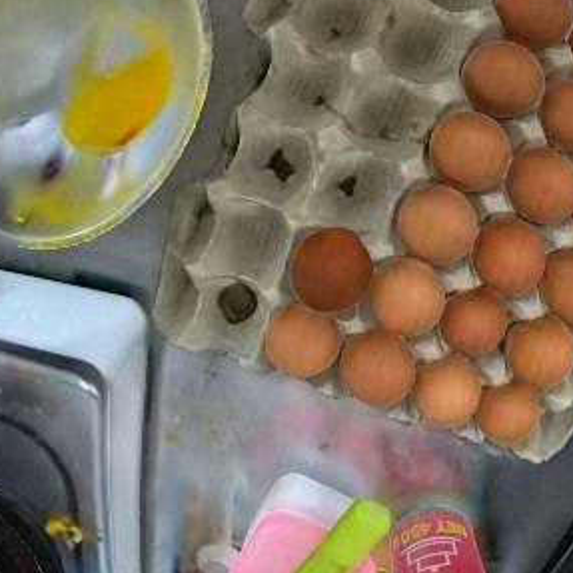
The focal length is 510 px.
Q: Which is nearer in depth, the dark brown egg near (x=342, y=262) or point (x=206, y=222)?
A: the dark brown egg near (x=342, y=262)
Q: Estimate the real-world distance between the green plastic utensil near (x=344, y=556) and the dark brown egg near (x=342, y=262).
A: 18.9 cm
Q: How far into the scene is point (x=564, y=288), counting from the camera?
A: 26.6 cm
